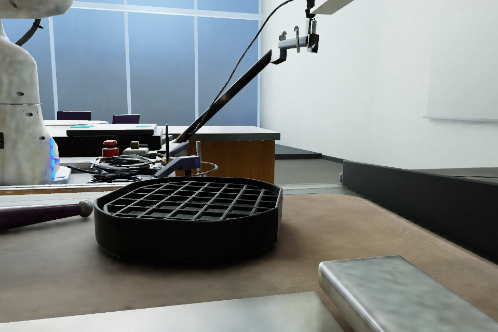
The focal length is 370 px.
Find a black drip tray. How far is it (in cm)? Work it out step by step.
Location: (264, 226)
Endpoints: (94, 215), (280, 222)
Apparent size = sqrt((280 - 94)^2 + (222 - 215)^2) = 186 px
Real size: about 9.4 cm
Distance from the camera = focal length * real size / apparent size = 370 * 9.4 / 186 = 18.7 cm
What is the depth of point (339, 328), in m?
0.115
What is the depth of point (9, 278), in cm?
16.2
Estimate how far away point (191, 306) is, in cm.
12.8
